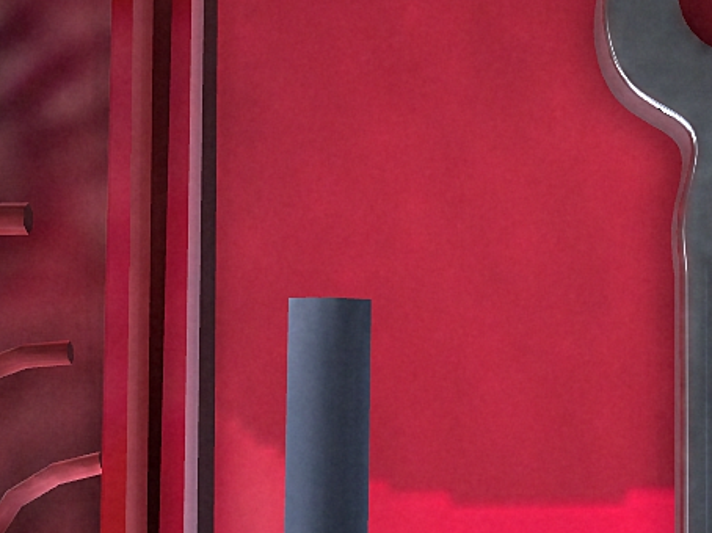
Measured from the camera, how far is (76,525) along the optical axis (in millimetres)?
140

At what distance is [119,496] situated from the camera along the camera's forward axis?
5.10 inches

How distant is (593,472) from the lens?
0.444 ft

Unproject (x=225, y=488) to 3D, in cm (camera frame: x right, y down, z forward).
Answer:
(-1.6, 2.7, 13.7)

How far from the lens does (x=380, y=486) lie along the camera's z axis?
136 millimetres

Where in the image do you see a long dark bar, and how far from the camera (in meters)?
(314, 331), 0.071 meters

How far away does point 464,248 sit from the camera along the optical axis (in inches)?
5.49

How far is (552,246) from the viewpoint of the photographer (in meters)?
0.139

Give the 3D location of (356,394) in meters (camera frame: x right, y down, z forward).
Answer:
(0.000, 0.008, 0.071)

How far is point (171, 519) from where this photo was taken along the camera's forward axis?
133mm

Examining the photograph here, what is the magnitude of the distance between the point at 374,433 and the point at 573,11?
2.34 inches

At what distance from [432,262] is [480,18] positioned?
3.2cm

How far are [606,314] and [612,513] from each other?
0.024 m

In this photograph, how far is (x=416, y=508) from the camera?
0.135 metres

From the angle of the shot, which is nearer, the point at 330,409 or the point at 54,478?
the point at 330,409
